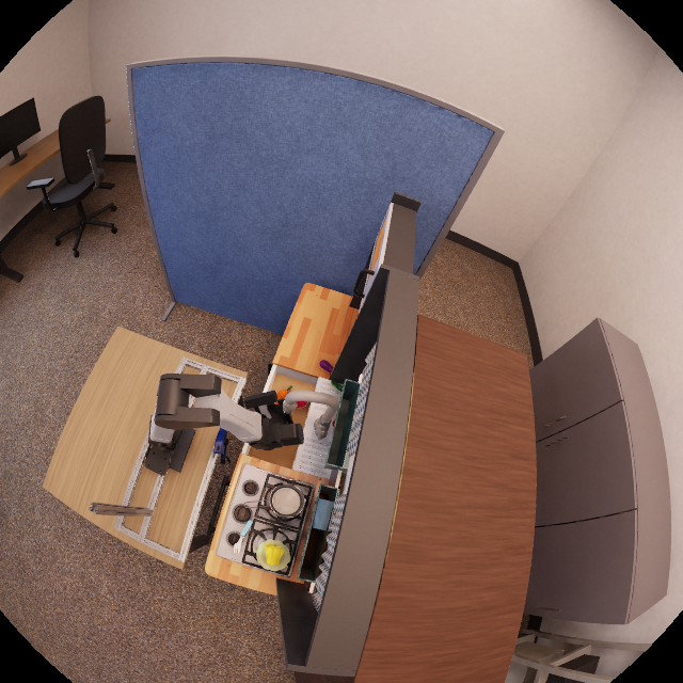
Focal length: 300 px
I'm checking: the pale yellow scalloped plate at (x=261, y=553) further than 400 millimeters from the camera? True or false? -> True.
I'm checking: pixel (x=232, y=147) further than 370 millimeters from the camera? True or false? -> True.
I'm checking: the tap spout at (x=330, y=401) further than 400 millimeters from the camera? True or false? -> True.
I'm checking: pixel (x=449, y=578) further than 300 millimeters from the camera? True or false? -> True.
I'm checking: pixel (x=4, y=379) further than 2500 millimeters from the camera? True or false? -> False.
